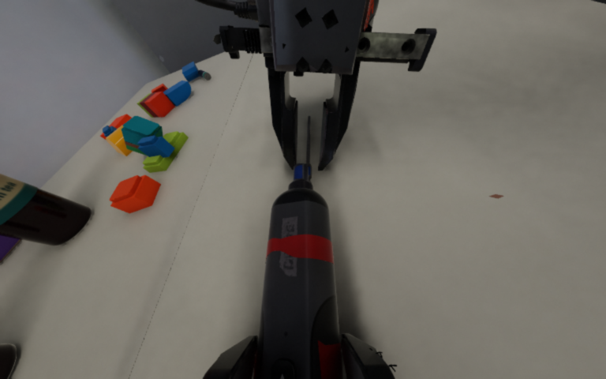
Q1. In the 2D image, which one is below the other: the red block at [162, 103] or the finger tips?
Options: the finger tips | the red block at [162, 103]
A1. the finger tips

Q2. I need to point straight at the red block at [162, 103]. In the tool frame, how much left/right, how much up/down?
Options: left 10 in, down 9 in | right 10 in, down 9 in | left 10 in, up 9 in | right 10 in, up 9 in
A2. left 10 in, up 9 in

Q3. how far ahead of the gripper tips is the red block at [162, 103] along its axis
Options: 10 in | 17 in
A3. 10 in

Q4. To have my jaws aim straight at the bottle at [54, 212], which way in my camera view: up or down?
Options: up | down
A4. up

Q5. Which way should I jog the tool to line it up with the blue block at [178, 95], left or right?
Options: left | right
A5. left

